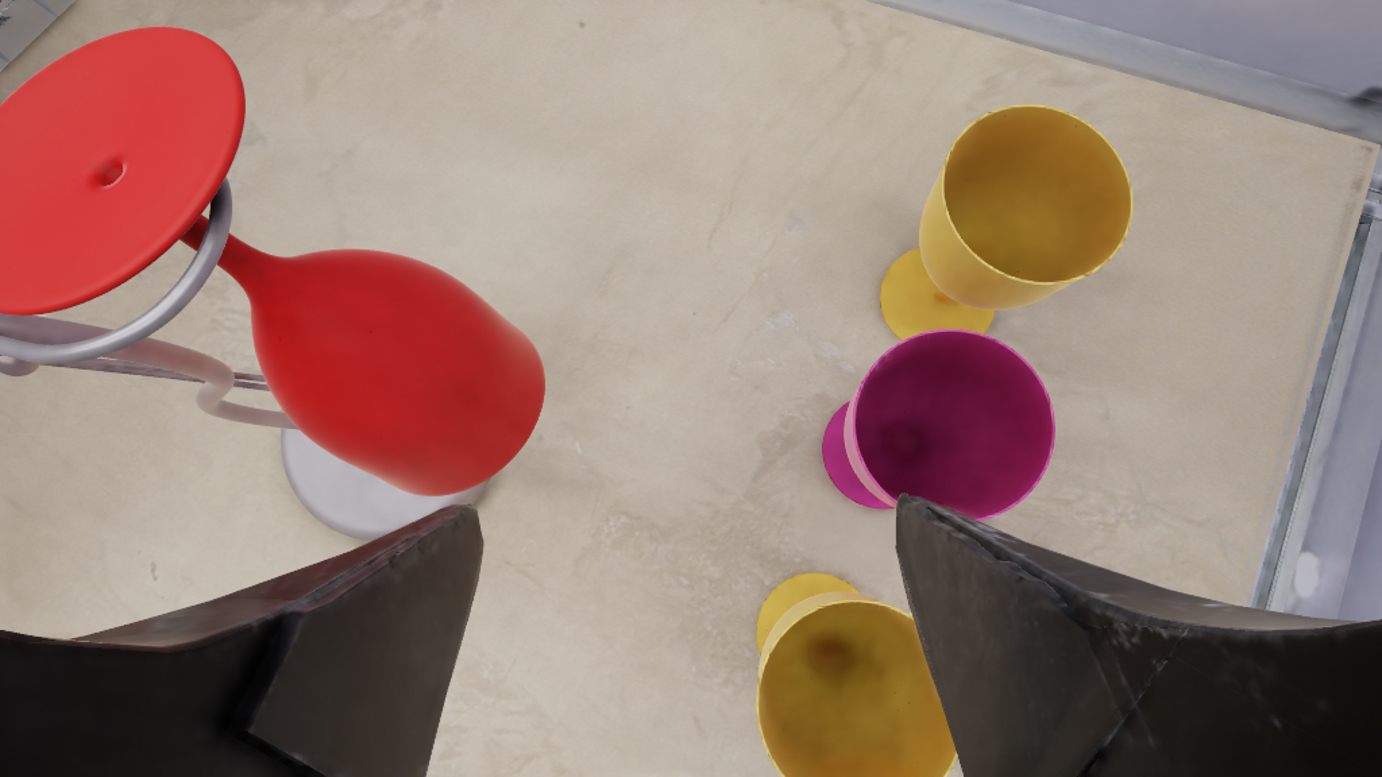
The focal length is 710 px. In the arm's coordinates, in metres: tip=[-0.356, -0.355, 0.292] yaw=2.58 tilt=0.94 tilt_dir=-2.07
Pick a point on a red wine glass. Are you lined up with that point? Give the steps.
Red wine glass: at (448, 377)
Where the gripper would land if lowered vertically: (728, 501)
Error right in the picture ≈ -0.088 m
Error up in the picture ≈ 0.042 m
Picture right, in the arm's axes = (cos(yaw), sin(yaw)) = (cos(2.58), sin(2.58)) = (-0.846, 0.533)
Picture up, in the arm's axes = (-sin(yaw), cos(yaw)) = (-0.533, -0.846)
Move = error right · picture right + error up · picture up = -0.088 · (-0.846, 0.533) + 0.042 · (-0.533, -0.846) = (0.052, -0.082) m
Goal = tip + move = (-0.356, -0.355) + (0.052, -0.082) = (-0.304, -0.437) m
Length of the move = √(0.052² + (-0.082)²) = 0.097 m
Lined up (within 0.02 m)? 0.097 ≥ 0.02, so no
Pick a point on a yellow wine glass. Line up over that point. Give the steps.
Yellow wine glass: at (1054, 207)
Where the gripper would land if lowered vertically: (728, 501)
Error right in the picture ≈ 0.176 m
Error up in the picture ≈ 0.147 m
Picture right, in the arm's axes = (cos(yaw), sin(yaw)) = (cos(2.58), sin(2.58)) = (-0.846, 0.533)
Picture up, in the arm's axes = (-sin(yaw), cos(yaw)) = (-0.533, -0.846)
Move = error right · picture right + error up · picture up = 0.176 · (-0.846, 0.533) + 0.147 · (-0.533, -0.846) = (-0.227, -0.031) m
Goal = tip + move = (-0.356, -0.355) + (-0.227, -0.031) = (-0.583, -0.386) m
Length of the move = √((-0.227)² + (-0.031)²) = 0.229 m
Lined up before the move (within 0.02 m)? 0.229 ≥ 0.02, so no
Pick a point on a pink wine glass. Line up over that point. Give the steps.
Pink wine glass: at (890, 439)
Where the gripper would land if lowered vertically: (728, 501)
Error right in the picture ≈ 0.095 m
Error up in the picture ≈ 0.034 m
Picture right, in the arm's axes = (cos(yaw), sin(yaw)) = (cos(2.58), sin(2.58)) = (-0.846, 0.533)
Picture up, in the arm's axes = (-sin(yaw), cos(yaw)) = (-0.533, -0.846)
Move = error right · picture right + error up · picture up = 0.095 · (-0.846, 0.533) + 0.034 · (-0.533, -0.846) = (-0.098, 0.022) m
Goal = tip + move = (-0.356, -0.355) + (-0.098, 0.022) = (-0.454, -0.333) m
Length of the move = √((-0.098)² + 0.022²) = 0.100 m
Lined up before the move (within 0.02 m)? 0.100 ≥ 0.02, so no
